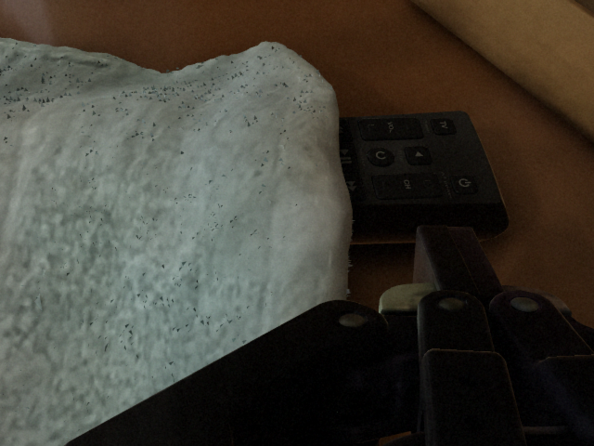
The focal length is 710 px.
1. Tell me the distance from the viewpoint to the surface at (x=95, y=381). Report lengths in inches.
7.4
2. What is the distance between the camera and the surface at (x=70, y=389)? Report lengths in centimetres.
18.6
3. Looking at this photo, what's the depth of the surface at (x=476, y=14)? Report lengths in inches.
11.9
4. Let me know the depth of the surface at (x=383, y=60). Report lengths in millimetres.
305
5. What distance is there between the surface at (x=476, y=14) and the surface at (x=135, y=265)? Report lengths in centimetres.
19.0
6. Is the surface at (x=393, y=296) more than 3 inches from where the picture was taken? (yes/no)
Yes
